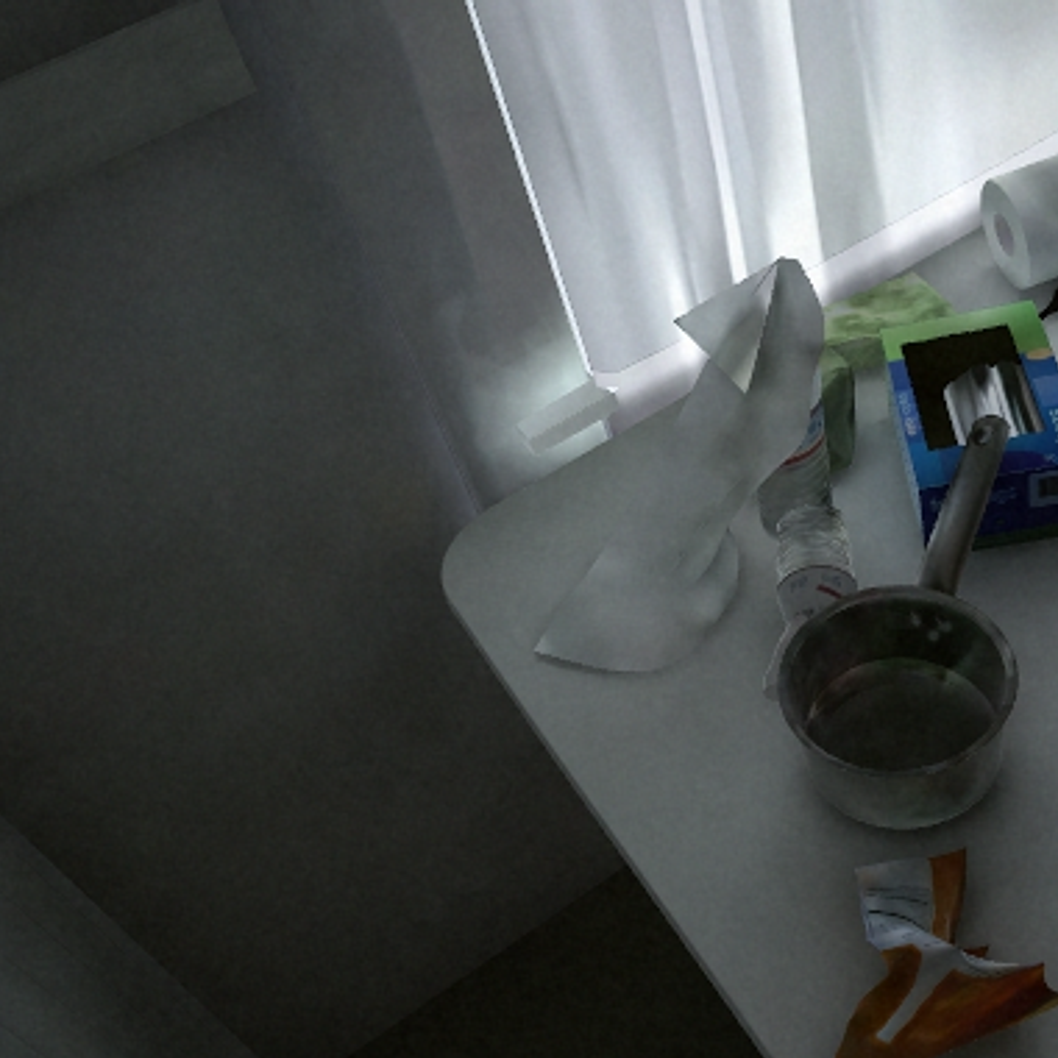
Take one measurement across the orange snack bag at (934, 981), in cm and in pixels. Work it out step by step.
True span ≈ 11.3 cm
Opposite edges: (885, 863), (962, 1046)
Span in pixels = √((962 − 885)² + (1046 − 863)²) = 199 px
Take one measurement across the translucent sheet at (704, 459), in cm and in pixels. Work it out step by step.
True span ≈ 33.8 cm
Opposite edges: (615, 670), (791, 259)
Span in pixels = √((791 − 615)² + (670 − 259)²) = 447 px
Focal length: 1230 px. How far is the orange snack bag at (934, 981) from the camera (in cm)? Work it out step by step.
Distance from the camera = focal length × true span / span in pixels = 1230 × 11.3 / 199 = 69.8 cm
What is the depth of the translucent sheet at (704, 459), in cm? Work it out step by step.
Distance from the camera = focal length × true span / span in pixels = 1230 × 33.8 / 447 = 93.0 cm
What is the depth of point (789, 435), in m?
0.879
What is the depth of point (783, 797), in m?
0.838
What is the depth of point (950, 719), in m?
0.849
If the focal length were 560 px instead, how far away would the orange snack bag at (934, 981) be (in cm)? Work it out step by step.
Distance from the camera = focal length × true span / span in pixels = 560 × 11.3 / 199 = 31.8 cm
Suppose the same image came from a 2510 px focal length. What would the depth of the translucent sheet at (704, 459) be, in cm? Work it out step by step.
Distance from the camera = focal length × true span / span in pixels = 2510 × 33.8 / 447 = 189.8 cm
